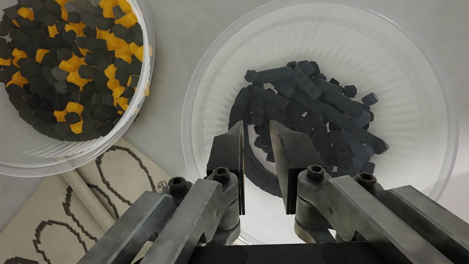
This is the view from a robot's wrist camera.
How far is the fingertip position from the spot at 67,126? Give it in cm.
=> 13.4 cm.
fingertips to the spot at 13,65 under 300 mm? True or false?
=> True.
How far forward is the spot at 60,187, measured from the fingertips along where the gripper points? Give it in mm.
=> 23 mm.
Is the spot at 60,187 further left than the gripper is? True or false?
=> True.
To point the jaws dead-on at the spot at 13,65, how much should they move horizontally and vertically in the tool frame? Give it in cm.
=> Left: 17.8 cm; up: 2.4 cm.
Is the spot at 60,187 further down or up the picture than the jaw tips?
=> Down.
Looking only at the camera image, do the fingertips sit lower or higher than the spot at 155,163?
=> Higher.
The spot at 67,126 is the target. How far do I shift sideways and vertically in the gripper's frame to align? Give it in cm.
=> Left: 13.1 cm; down: 1.3 cm.
